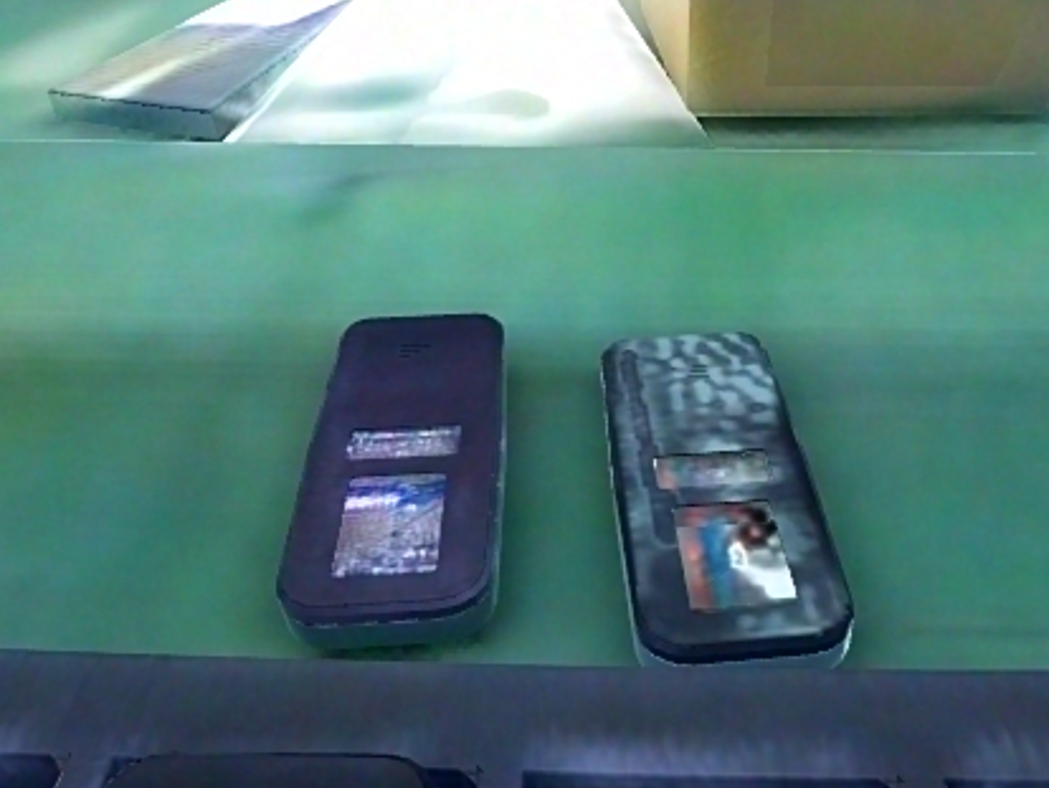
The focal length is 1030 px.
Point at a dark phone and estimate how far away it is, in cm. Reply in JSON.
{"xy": [692, 589], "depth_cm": 22.3}
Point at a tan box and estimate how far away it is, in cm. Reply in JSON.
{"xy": [961, 26], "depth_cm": 45.6}
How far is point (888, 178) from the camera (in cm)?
40.6
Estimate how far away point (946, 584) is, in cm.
24.1
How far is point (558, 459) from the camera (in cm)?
27.6
